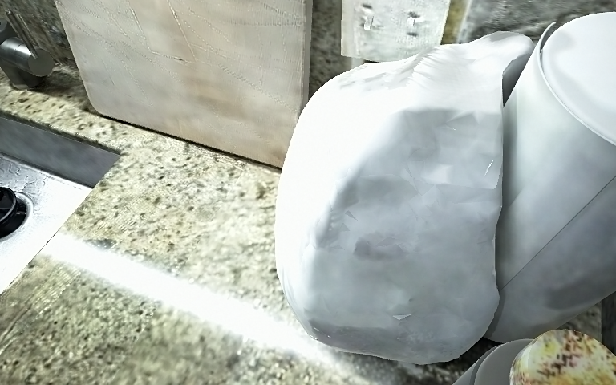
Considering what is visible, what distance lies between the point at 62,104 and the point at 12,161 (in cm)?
23.1

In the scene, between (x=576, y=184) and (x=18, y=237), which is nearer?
(x=576, y=184)

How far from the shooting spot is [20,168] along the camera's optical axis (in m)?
0.798

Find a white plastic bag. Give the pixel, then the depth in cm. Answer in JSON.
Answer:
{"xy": [374, 243], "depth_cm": 32.1}

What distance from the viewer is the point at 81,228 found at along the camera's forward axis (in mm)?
535

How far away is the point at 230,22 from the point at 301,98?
4.55 inches

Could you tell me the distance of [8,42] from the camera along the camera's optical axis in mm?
639

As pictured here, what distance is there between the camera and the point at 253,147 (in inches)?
22.62

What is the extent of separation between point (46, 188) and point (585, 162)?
2.729 ft

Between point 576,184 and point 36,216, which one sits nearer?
point 576,184

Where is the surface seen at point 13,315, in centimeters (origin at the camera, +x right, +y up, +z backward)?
(-33.0, -13.8, -46.8)

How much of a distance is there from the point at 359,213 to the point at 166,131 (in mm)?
413

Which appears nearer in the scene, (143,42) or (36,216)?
(143,42)

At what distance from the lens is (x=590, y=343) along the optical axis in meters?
0.217

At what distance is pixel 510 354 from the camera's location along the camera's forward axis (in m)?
0.246

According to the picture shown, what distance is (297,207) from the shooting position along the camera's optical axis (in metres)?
0.360

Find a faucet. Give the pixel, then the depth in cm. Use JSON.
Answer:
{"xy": [19, 66], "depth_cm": 64.2}

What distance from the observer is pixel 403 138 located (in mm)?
286

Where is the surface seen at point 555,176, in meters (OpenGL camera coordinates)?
(0.160, 0.010, -0.270)
